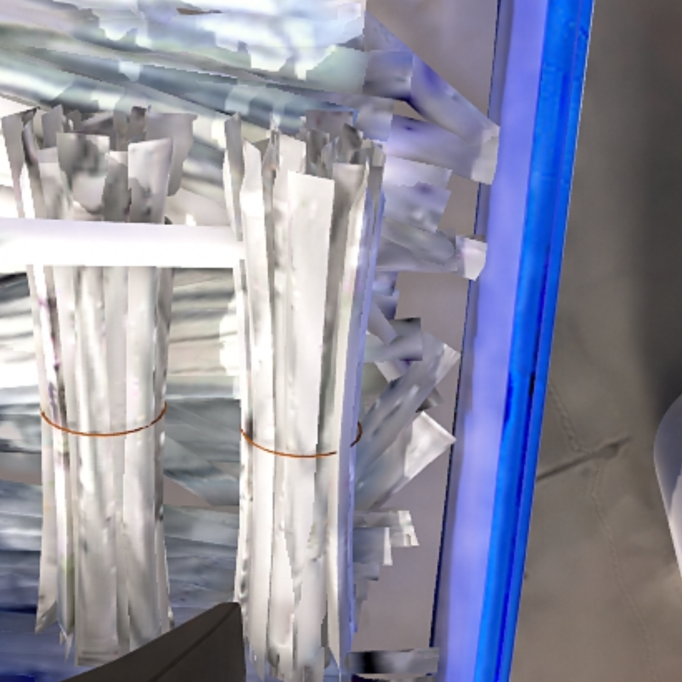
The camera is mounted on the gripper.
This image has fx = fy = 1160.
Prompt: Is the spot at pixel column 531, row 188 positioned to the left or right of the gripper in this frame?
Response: Confirmed: right.

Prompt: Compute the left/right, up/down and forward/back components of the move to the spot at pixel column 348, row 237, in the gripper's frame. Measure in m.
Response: It's 0.059 m to the left, 0.032 m down and 0.341 m forward.

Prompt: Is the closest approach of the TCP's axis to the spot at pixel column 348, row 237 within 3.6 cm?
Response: No.

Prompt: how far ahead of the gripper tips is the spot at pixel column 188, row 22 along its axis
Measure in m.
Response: Roughly 0.383 m ahead of the tips.

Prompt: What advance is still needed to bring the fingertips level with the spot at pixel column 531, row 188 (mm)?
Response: 271 mm more.

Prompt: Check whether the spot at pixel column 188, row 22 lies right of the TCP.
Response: No.

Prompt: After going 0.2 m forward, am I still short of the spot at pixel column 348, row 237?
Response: Yes.

